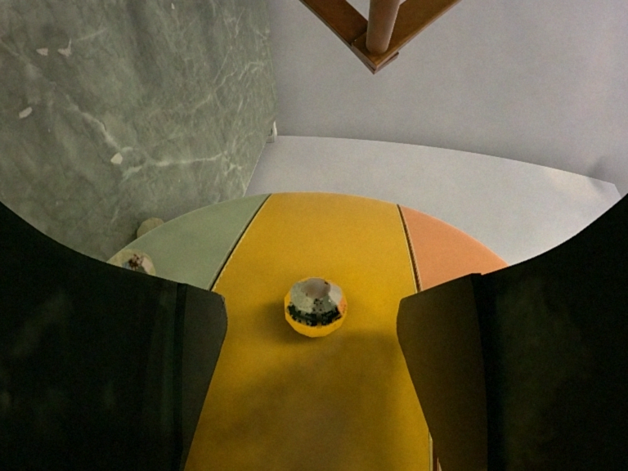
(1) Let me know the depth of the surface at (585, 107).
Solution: 39.7 cm
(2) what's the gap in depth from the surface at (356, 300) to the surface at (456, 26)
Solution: 25.7 cm
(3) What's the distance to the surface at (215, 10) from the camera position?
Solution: 23.9 cm
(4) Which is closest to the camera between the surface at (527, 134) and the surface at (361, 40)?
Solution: the surface at (361, 40)
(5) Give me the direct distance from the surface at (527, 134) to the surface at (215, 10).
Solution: 59.4 cm
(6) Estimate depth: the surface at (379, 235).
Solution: 15.0 cm
